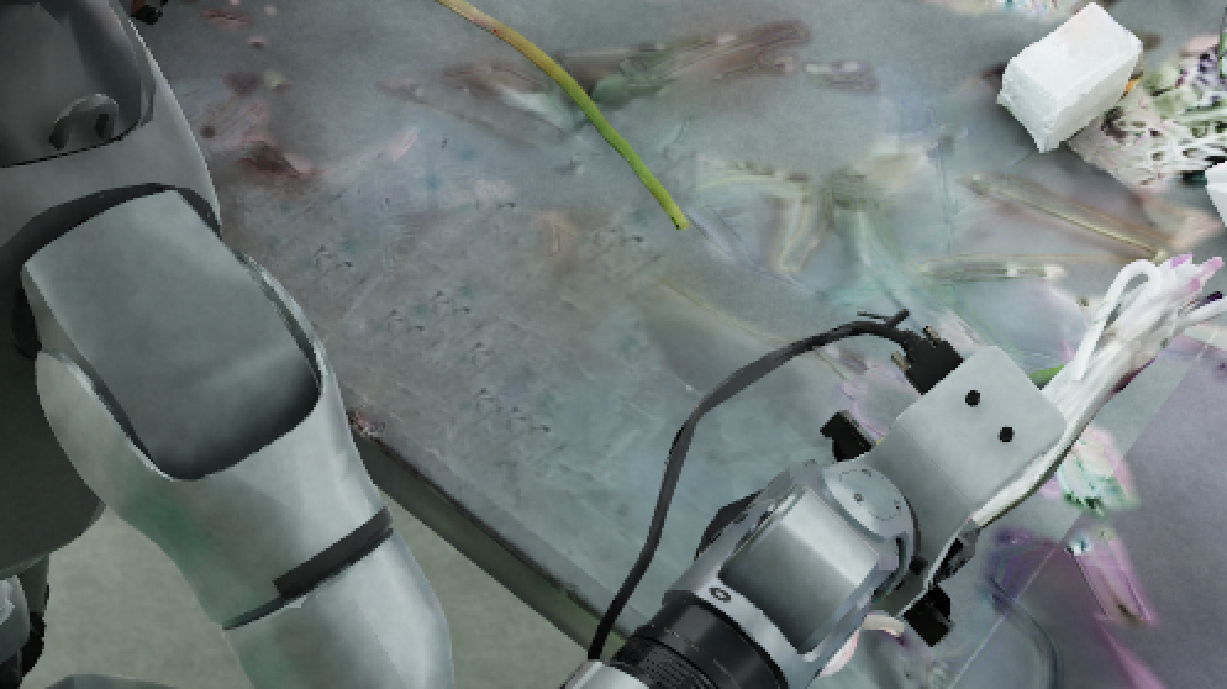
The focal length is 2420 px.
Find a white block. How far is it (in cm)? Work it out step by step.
Pixel: (1067, 92)
Opposite edges: (1017, 119), (1126, 29)
Size in pixels = √((1126 - 1017)² + (119 - 29)²) = 141 px
Physical size ≈ 7.2 cm
Distance = focal length × physical size / size in pixels = 2420 × 7.2 / 141 = 123.6 cm
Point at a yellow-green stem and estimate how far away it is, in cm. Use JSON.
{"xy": [559, 80], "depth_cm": 118.9}
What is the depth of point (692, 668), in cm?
82.5
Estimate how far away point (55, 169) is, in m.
0.753
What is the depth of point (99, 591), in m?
1.830
